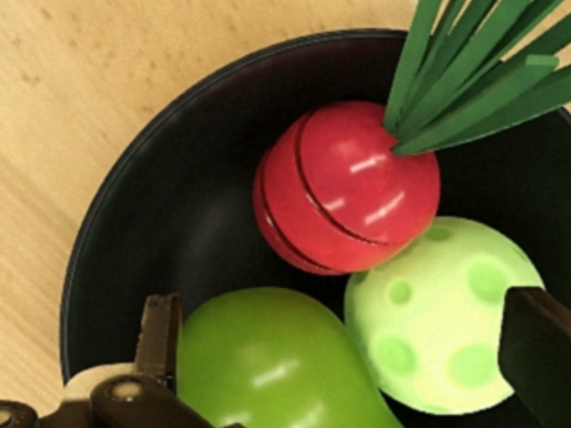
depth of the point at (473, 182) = 9.7 inches
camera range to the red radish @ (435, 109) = 7.2 inches
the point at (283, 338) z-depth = 7.9 inches
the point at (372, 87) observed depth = 8.7 inches
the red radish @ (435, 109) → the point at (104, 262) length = 4.2 inches
